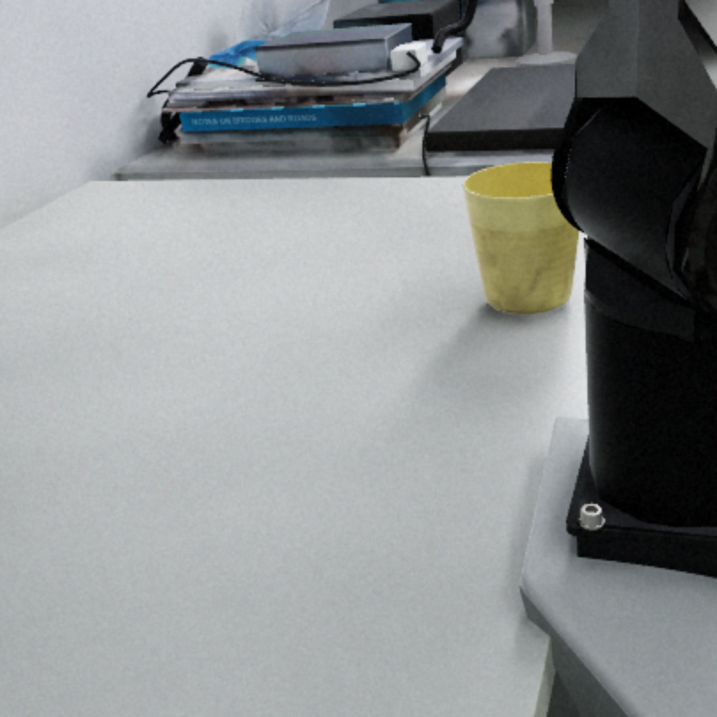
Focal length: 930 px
Which sits closer to the camera, the yellow cup near (x=512, y=206) or the book near (x=304, y=133), in this frame?
yellow cup
Work out how far the spot at pixel (x=240, y=354) is from the camera's viewpoint. Use cm. Just the number.
59.8
Estimate the real-world distance between the yellow cup near (x=512, y=206) and the spot at pixel (x=176, y=474). Use cm. Just the number.
24.8
How much distance lies between the book near (x=304, y=133) and the spot at pixel (x=155, y=641), point to point? Use cm. Just the number.
76.0
